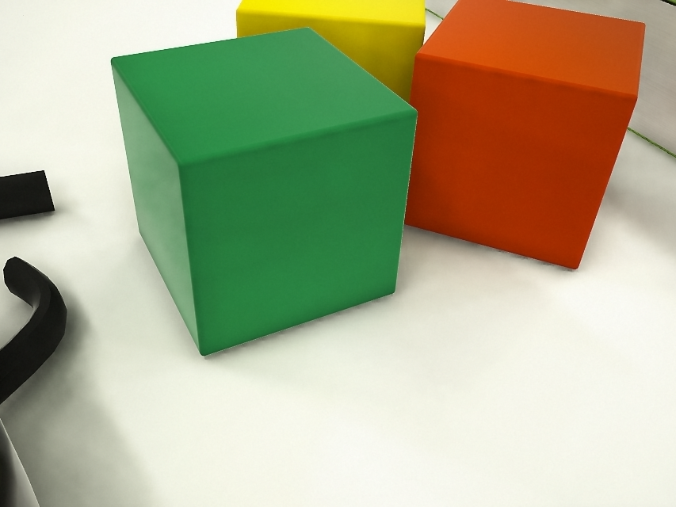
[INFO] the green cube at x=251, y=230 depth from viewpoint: 13 cm.
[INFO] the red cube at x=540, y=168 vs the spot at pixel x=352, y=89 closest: The spot at pixel x=352, y=89.
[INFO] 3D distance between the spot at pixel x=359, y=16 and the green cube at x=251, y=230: 8 cm.
